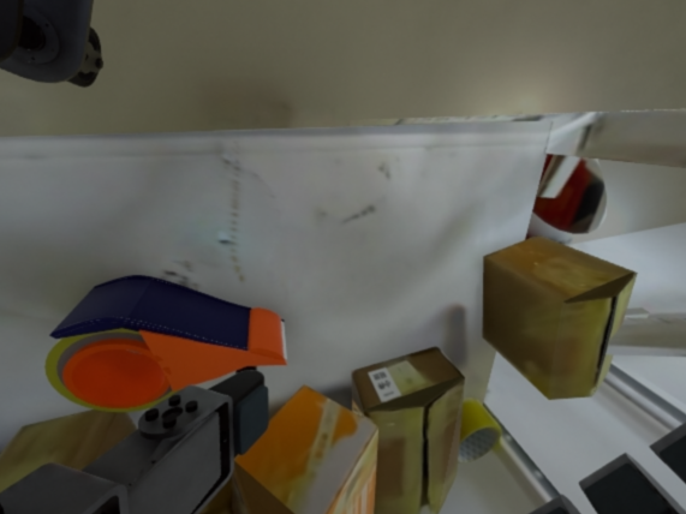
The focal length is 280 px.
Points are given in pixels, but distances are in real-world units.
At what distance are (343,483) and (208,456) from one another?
0.20m

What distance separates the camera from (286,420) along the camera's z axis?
306 millimetres

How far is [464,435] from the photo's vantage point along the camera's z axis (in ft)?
1.38

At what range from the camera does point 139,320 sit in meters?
0.21

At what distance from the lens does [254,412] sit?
0.386 feet

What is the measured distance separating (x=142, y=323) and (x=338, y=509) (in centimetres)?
22.6

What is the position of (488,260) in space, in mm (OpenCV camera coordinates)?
(175, 4, 339)

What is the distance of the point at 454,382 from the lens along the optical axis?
33.2 cm

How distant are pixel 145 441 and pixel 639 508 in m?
0.18

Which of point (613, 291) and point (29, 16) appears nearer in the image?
point (613, 291)

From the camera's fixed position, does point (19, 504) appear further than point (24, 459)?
No

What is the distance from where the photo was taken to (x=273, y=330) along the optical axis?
0.27 m

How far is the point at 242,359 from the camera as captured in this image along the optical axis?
0.24m

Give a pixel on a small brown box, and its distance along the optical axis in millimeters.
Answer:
[524,305], 306 millimeters

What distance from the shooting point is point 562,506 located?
0.12 m

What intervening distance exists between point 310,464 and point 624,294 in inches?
12.97

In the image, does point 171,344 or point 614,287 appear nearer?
point 171,344

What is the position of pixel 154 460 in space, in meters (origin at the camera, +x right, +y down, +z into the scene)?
(-0.054, 0.059, 0.083)
